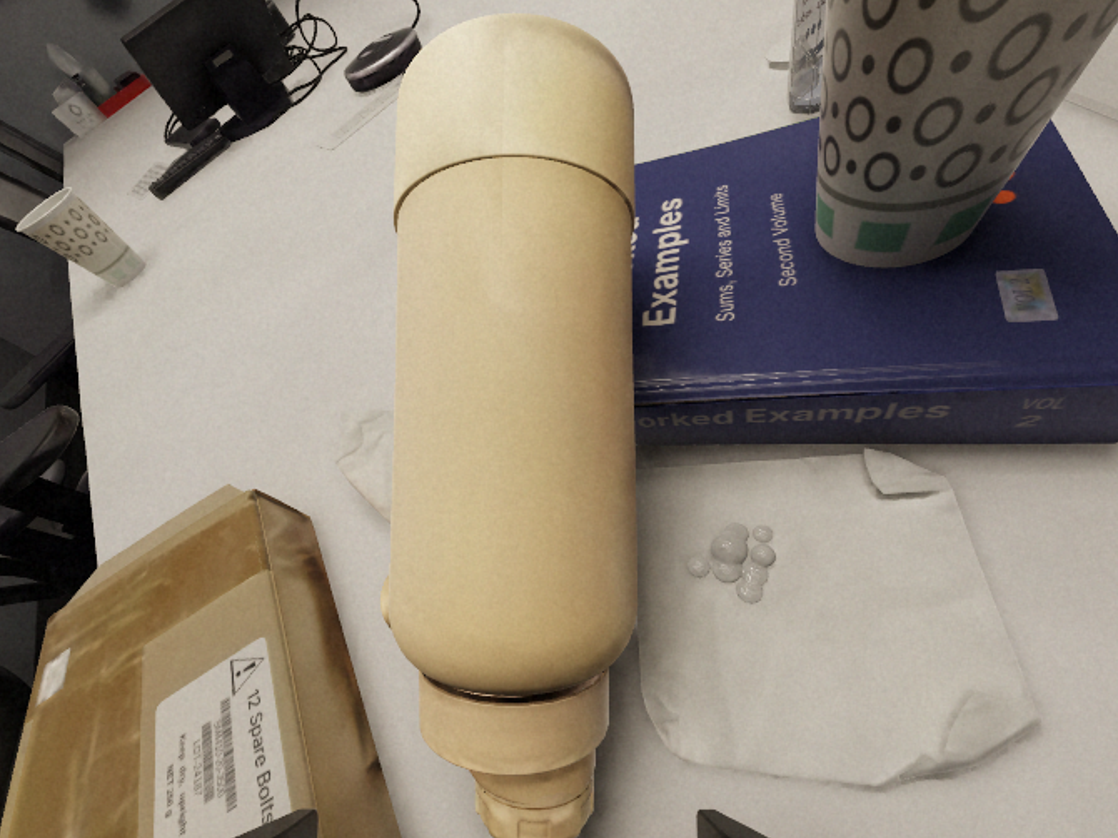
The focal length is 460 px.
At full length, the tan water bottle at (526, 176) measures close to 8.1 in.
Looking at the white crumpled paper at (826, 653) and the black screen at (217, 15), what sits nearer the lens is the white crumpled paper.
From the camera's viewpoint, the closer of the tan water bottle at (526, 176) and the long black slab is the tan water bottle.
The tan water bottle at (526, 176) is roughly 3.1 in across.
